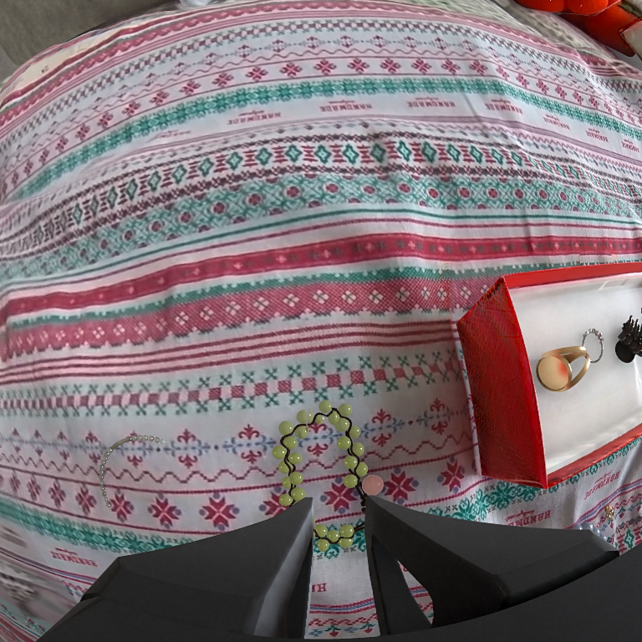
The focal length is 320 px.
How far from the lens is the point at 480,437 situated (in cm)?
15.4

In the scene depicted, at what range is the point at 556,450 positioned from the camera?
120mm

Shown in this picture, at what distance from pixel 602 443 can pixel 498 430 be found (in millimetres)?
62

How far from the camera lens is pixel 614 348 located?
135 millimetres

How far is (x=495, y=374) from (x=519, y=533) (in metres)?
0.12

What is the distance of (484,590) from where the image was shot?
2.2 centimetres

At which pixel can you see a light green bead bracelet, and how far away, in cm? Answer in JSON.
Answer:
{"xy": [373, 485], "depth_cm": 12.7}

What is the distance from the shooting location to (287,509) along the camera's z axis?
6.9 centimetres

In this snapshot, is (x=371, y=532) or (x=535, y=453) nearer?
(x=371, y=532)

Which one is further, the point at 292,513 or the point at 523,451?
the point at 523,451

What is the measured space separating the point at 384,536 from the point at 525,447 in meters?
0.09

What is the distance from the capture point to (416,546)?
43mm

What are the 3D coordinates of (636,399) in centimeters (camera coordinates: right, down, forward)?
(19.6, 4.9, 12.5)

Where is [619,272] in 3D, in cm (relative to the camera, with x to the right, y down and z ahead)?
(18.3, -3.0, 13.4)

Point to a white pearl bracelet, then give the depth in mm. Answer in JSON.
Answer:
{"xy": [156, 440], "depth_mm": 133}

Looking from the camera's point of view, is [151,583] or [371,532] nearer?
[151,583]

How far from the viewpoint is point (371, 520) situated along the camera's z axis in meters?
0.08

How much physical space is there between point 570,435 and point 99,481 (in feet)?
0.82

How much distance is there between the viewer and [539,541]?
2.8 centimetres
